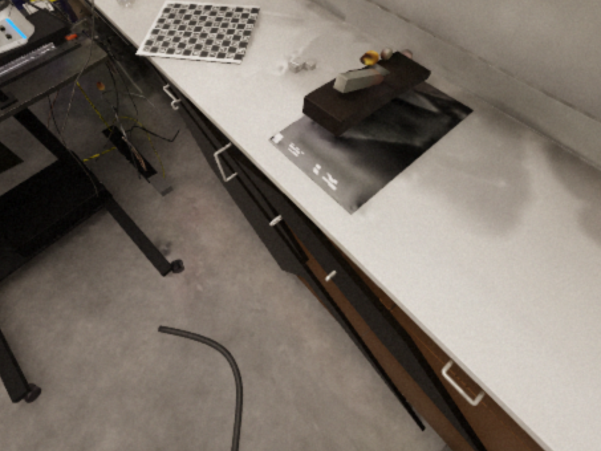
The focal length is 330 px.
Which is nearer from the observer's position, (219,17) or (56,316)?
(219,17)

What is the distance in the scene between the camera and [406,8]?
3.072 ft

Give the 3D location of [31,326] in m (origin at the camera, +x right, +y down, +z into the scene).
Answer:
(-1.253, 0.466, 1.506)

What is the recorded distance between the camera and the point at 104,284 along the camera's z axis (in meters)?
1.59

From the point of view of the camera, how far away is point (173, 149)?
1960 millimetres

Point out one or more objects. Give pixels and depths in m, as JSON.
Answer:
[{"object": "checkerboard calibration board", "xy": [189, 24], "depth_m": 1.096}]

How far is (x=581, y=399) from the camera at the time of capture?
61.7 centimetres

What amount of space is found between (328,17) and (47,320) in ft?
5.91

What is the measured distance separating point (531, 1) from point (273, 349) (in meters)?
1.43

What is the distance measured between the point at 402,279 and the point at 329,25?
92.1 centimetres

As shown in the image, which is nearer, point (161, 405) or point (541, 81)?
point (541, 81)

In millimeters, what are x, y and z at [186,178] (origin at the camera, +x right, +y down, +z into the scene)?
(-672, -280, 1864)

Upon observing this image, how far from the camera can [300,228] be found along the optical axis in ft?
3.03

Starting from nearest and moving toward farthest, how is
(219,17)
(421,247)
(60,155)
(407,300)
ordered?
(407,300)
(421,247)
(219,17)
(60,155)

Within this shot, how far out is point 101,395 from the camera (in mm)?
1389

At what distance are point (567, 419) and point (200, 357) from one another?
4.108 ft

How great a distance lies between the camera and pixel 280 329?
1503 mm

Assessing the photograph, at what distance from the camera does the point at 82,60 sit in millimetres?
1116
